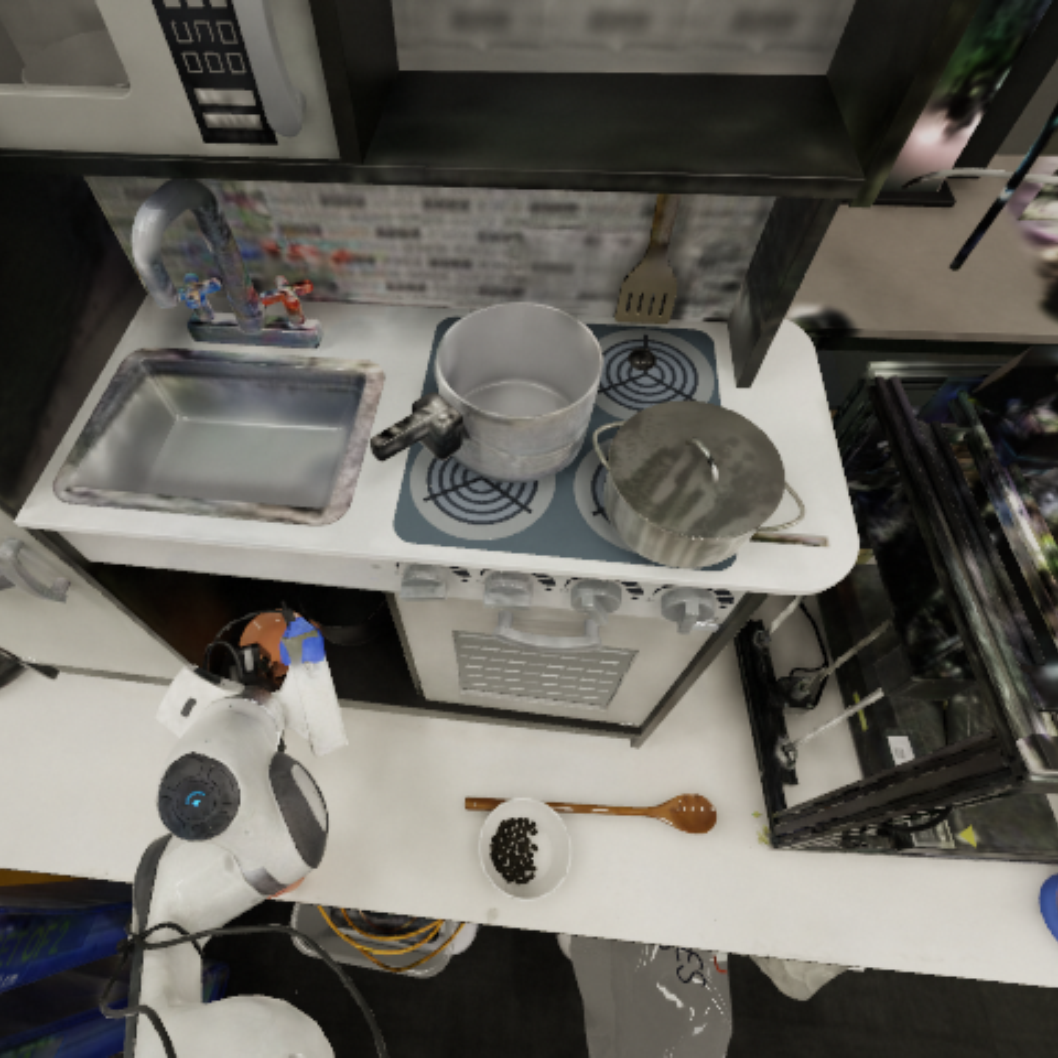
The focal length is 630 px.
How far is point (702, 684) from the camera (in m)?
0.94
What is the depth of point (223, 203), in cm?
56.2
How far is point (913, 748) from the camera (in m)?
0.81
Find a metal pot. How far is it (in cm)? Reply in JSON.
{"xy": [638, 527], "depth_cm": 44.1}
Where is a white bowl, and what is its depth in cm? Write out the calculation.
Pixel: (556, 858)
Edge pixels: (478, 849), (570, 849)
Size in the image = 570 − 478 = 92 px
Real size ≈ 11.7 cm
Depth = focal length × real size / size in the image = 630 × 11.7 / 92 = 80.1 cm
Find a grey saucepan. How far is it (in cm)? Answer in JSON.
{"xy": [494, 404], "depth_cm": 55.3}
